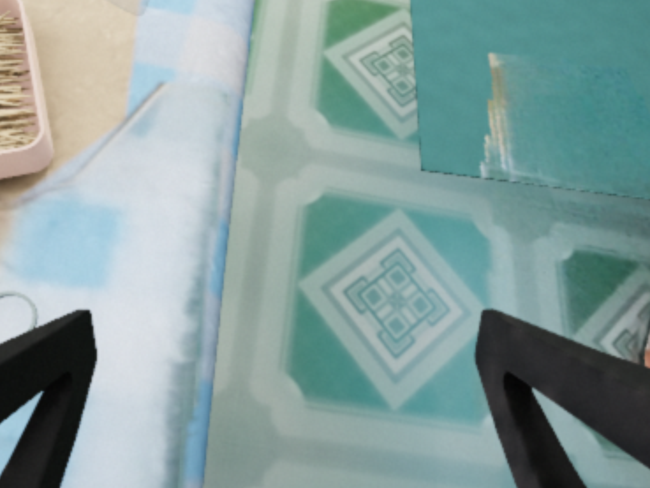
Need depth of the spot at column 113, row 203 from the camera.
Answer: Roughly 20.8 centimetres
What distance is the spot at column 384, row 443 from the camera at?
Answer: Roughly 77.4 centimetres
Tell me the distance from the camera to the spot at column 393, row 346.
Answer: Roughly 82.1 centimetres
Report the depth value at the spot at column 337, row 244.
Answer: Roughly 84.9 centimetres
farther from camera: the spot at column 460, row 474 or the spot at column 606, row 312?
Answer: The spot at column 606, row 312
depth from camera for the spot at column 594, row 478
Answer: Roughly 84.1 centimetres
